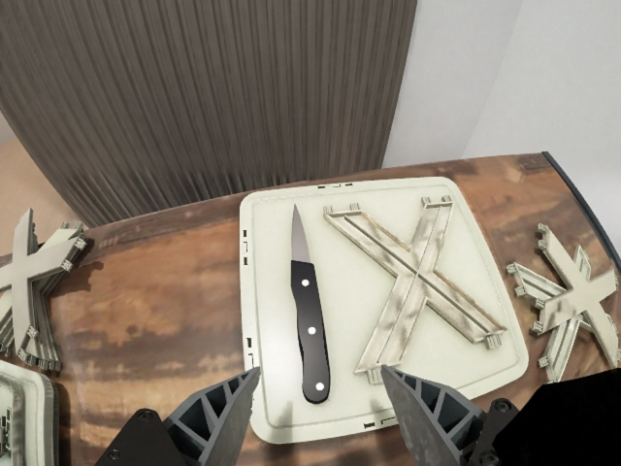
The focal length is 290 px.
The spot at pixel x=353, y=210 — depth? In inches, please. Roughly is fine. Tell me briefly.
Measured from the camera, the spot at pixel x=353, y=210 is 11 in away.

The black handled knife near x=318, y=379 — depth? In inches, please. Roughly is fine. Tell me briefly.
Measured from the camera, the black handled knife near x=318, y=379 is 7 in away.

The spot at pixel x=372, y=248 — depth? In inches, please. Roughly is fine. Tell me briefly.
Measured from the camera, the spot at pixel x=372, y=248 is 10 in away.

